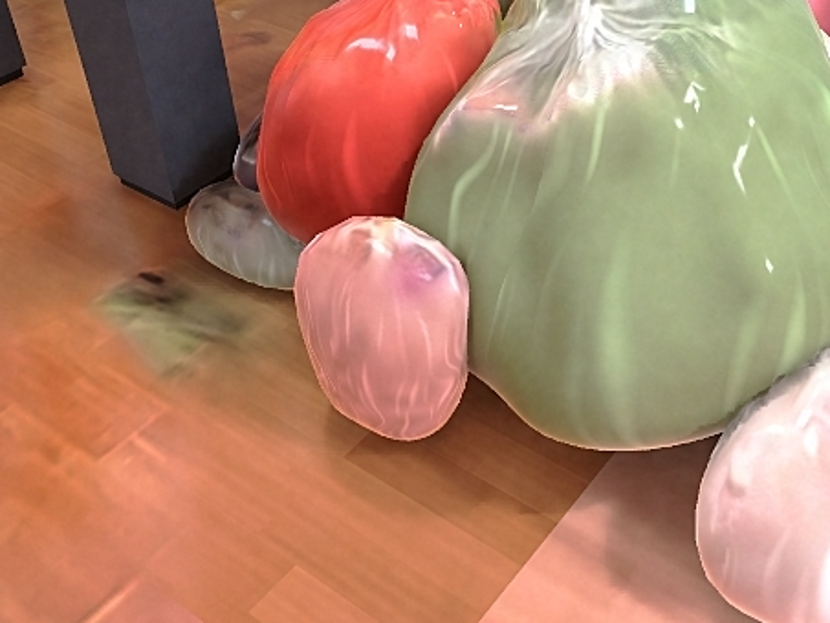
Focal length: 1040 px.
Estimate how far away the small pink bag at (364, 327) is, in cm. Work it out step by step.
Actual size: about 17.6 cm
Edges: (300, 327), (466, 327)
Size in pixels = 466 - 300 = 166 px
Depth = focal length * actual size / size in pixels = 1040 * 17.6 / 166 = 110.3 cm
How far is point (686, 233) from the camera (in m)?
0.95
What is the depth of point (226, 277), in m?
1.38
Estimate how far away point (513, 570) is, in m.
1.02
